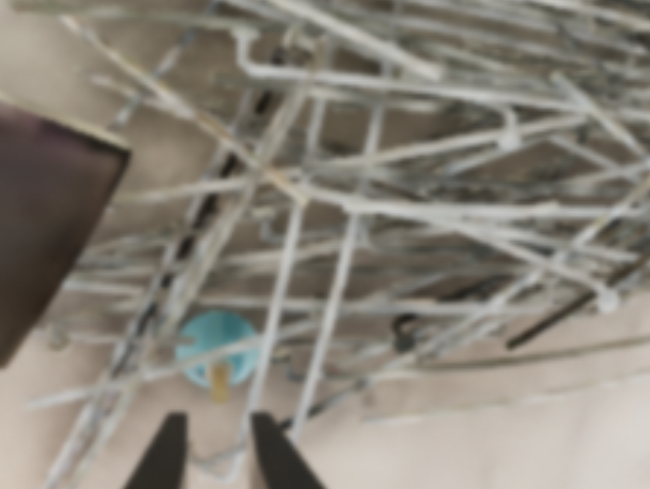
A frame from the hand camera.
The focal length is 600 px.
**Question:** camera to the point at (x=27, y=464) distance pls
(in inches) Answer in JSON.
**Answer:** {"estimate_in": 5.9}

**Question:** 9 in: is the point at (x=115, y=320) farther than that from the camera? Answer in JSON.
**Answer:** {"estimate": false}

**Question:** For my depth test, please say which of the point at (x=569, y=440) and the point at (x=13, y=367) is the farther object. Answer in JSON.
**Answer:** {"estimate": "point at (x=569, y=440)"}

